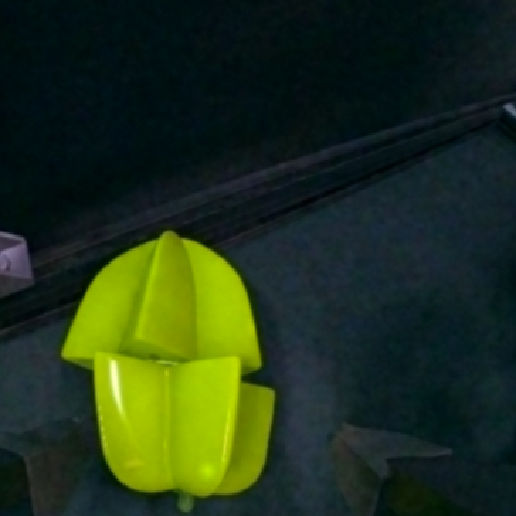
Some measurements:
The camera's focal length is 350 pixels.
In the tool frame, what's the up-or-down component of the offset to the point at (x=216, y=26) from the tool axis?
up: 4.6 inches
From the fingertips, how far forward (along the gripper axis) is the point at (x=216, y=26)?
approximately 1.1 inches
Is the target, the point at (x=44, y=296), left or right of where the fingers are?
left
Teleop check — nudging the hand 0.7 inches forward, would it still be short of the point at (x=44, y=296)?
yes
